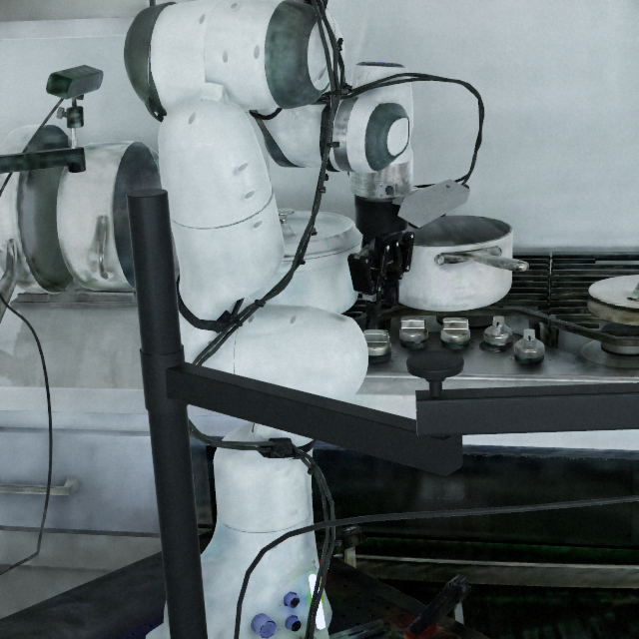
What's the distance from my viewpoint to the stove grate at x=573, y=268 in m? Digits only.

2.11

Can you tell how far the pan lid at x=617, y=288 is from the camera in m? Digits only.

1.91

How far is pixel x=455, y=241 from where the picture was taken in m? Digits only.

2.03

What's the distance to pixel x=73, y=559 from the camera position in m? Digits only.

1.92

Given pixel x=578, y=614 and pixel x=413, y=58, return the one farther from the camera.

pixel x=413, y=58

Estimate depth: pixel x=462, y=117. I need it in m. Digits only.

2.21

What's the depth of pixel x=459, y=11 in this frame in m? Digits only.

2.16

